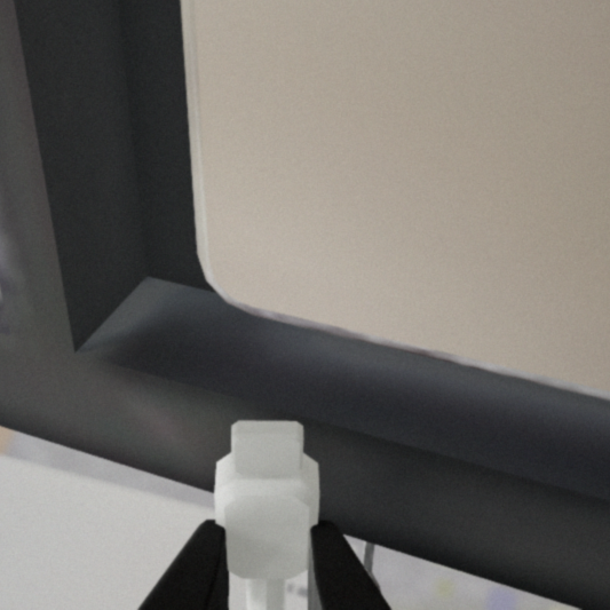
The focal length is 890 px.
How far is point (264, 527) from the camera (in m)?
0.106
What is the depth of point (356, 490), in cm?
11.9
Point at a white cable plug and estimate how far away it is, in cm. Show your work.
Location: (260, 466)
Edges: (215, 515), (317, 515)
Apparent size = 317 − 215 = 102 px
Real size ≈ 1.2 cm
Distance = focal length × real size ÷ apparent size = 890 × 1.2 ÷ 102 = 10.5 cm
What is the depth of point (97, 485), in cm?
38.9
